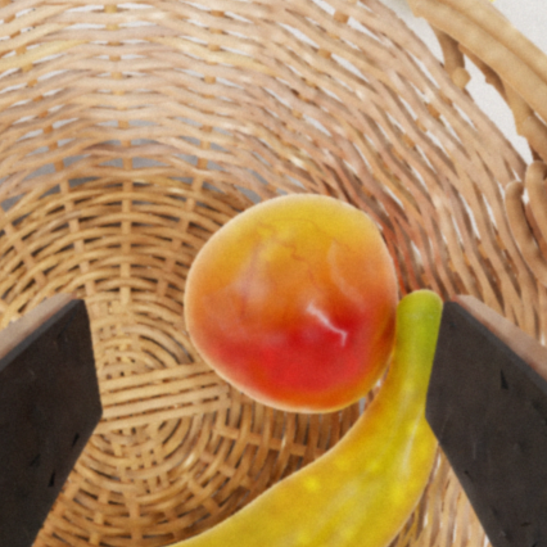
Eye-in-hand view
Prompt: Using depth, how far is the spot at (53, 379) from the spot at (399, 512)? [cm] Round it. Spell it out.
Response: nine centimetres

Prompt: How much deeper does the spot at (158, 393) sit in the image than the spot at (487, 159)? [cm] Round it. Spell it out.
Response: six centimetres

Prompt: camera to the banana @ (351, 507) distance pls
[cm] Round it. Spell it out.
Response: ten centimetres

Prompt: Given the spot at (87, 419) and the spot at (399, 512), return the one farther from the camera.
Response: the spot at (399, 512)

Prompt: Can you tell how far the spot at (53, 379) is from the camera? [cm] Round it. Spell it out.
Response: six centimetres

Prompt: Do you think the spot at (184, 211) or the spot at (379, 248) is closer to the camera?
Response: the spot at (379, 248)

